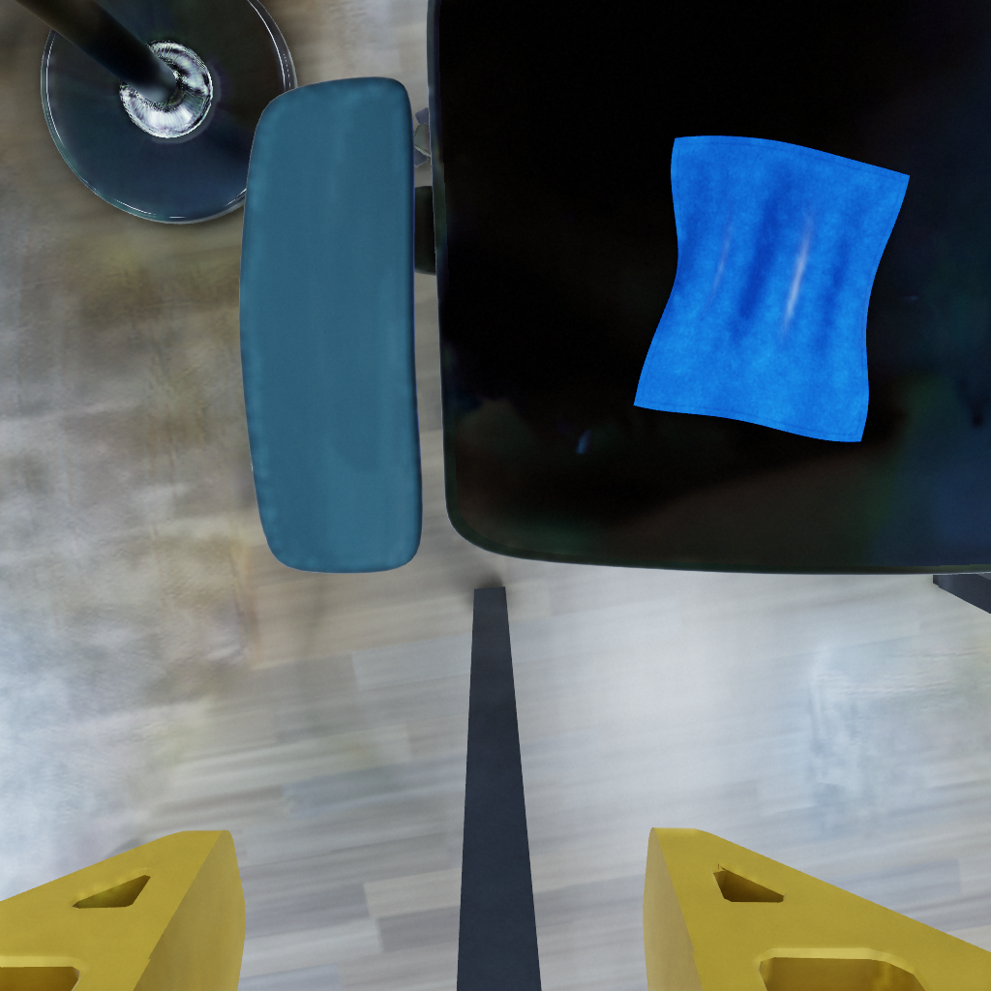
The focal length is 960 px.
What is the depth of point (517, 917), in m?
0.532
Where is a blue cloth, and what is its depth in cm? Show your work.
Location: (806, 209)
Endpoints: (745, 420), (794, 144)
Size in pixels = sqrt((794 - 745)**2 + (420 - 144)**2) = 280 px
Actual size ~ 20.0 cm
Distance from the camera = focal length * actual size / size in pixels = 960 * 20.0 / 280 = 68.6 cm
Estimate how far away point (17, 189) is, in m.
1.225
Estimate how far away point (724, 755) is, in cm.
134.4
